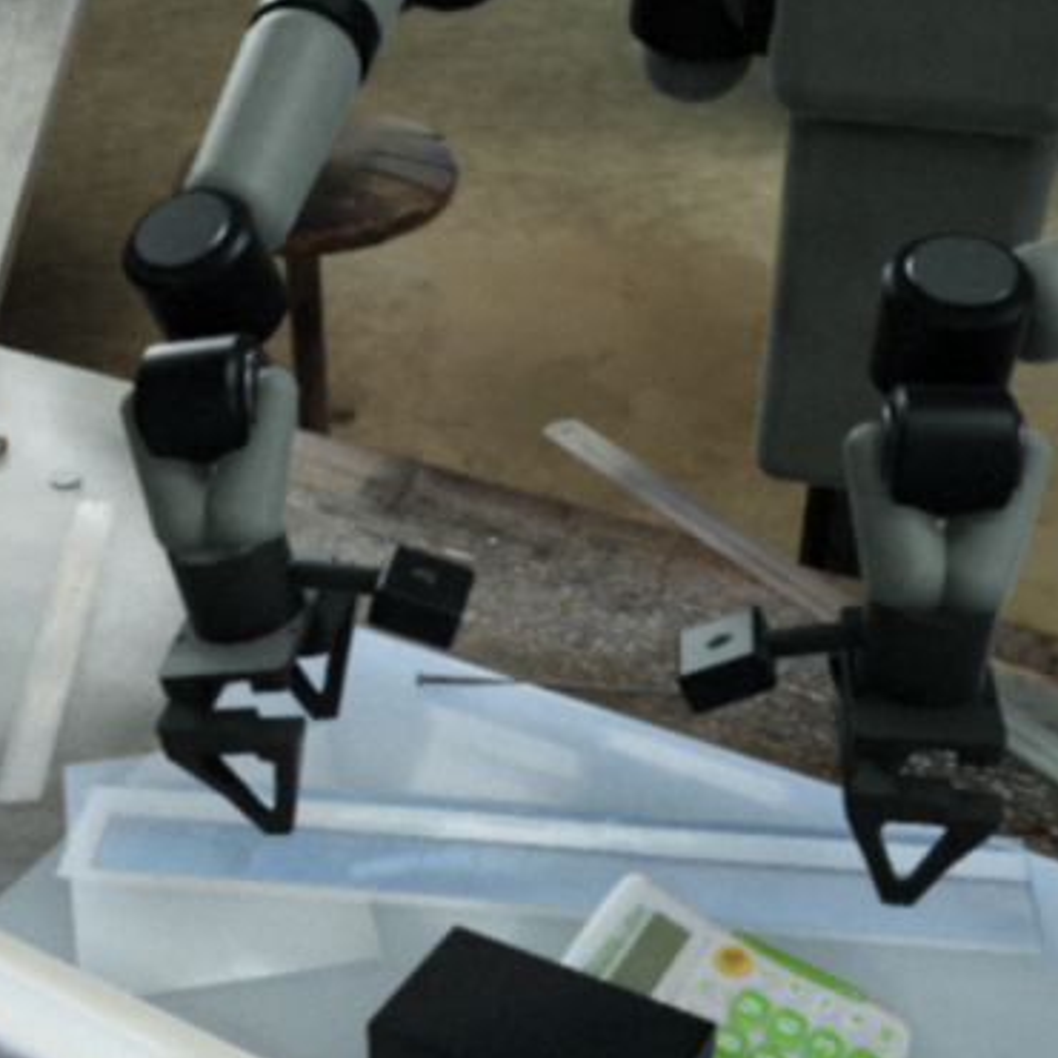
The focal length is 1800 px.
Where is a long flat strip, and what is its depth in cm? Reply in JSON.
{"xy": [596, 879], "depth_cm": 90.4}
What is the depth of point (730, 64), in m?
1.19
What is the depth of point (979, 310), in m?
0.77
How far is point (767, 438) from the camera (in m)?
1.30
